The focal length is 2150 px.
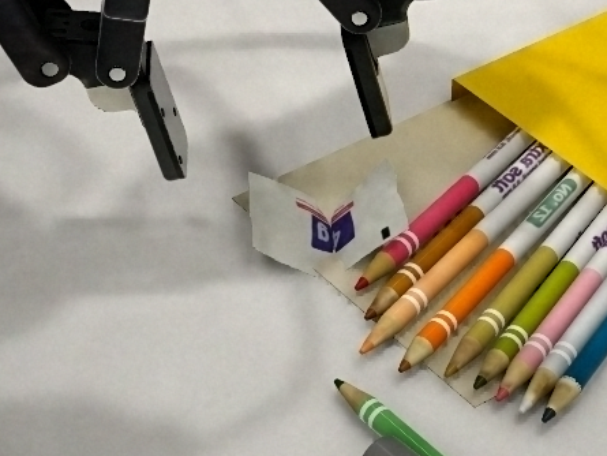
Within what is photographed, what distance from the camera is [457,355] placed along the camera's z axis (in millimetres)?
609

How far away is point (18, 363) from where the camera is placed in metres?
0.622

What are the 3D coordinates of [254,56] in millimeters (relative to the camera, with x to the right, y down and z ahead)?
(-17, -59, 741)

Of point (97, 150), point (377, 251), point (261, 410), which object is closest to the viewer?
point (261, 410)

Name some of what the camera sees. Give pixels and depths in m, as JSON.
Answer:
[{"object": "orange pencil", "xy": [441, 325], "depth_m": 0.618}, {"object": "olive pencil", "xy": [547, 251], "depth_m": 0.642}]

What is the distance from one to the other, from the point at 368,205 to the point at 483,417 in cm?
8.8

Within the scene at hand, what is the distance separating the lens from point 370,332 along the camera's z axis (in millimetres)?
629

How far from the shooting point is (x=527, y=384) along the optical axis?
0.610 meters

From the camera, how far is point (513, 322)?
0.618 m

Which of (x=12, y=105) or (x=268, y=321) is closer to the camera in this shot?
(x=268, y=321)

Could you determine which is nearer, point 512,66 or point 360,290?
point 360,290

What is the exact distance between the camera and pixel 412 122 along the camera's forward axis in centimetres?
70.7

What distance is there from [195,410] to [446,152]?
139mm

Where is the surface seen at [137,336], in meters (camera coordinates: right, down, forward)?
(-0.048, 0.032, 0.630)

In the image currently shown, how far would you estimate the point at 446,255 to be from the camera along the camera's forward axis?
64.2cm

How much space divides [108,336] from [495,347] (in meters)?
0.113

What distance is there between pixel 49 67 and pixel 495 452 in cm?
16.3

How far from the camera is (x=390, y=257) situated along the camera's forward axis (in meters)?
0.642
